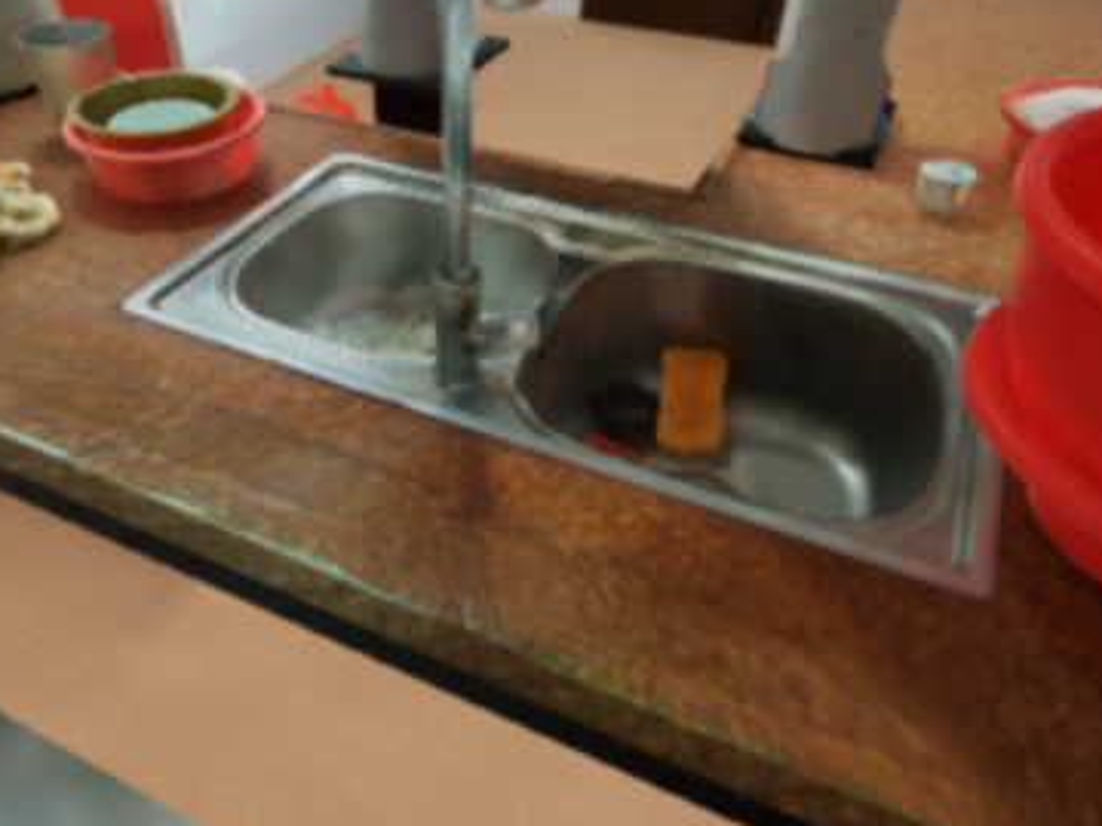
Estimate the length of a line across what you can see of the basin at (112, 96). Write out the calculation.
True size ≈ 18.7 cm
Edges: (67, 112), (230, 112)
Size in the image = 230 - 67 = 163 px
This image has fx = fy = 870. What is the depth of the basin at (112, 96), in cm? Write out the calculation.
Depth = focal length · true size / size in the image = 870 · 18.7 / 163 = 99.8 cm
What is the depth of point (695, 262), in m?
0.951
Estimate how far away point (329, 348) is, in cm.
83.0
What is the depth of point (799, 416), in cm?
100.5
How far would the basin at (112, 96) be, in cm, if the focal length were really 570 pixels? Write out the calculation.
Depth = focal length · true size / size in the image = 570 · 18.7 / 163 = 65.4 cm
